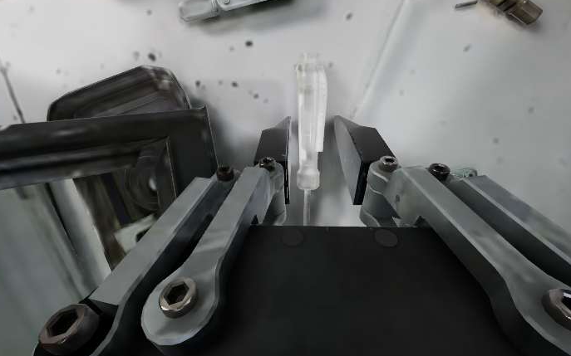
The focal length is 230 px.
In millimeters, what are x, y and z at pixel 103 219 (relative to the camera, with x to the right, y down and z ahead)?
(-110, 25, 136)

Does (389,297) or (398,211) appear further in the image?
(398,211)

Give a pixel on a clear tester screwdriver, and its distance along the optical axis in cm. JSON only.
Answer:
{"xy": [309, 118], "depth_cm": 11.9}

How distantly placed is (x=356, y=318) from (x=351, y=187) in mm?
59

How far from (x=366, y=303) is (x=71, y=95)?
17.0 centimetres

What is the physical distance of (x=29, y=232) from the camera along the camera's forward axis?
0.128 meters

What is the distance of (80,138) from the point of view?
8.7cm

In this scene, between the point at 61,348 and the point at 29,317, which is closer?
the point at 61,348

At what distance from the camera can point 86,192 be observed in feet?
0.431

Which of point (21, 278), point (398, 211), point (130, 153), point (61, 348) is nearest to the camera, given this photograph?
point (61, 348)

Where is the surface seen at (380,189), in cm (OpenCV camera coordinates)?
(2.9, 0.4, 6.9)

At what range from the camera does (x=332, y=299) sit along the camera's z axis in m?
0.038

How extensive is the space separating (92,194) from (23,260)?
4.9 centimetres

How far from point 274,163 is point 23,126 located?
3.84 inches

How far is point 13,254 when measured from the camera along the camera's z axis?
0.124 metres

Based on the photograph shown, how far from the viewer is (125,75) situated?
4.74 inches

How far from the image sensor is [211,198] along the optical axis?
5.6 cm

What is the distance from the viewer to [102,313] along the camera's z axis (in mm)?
37
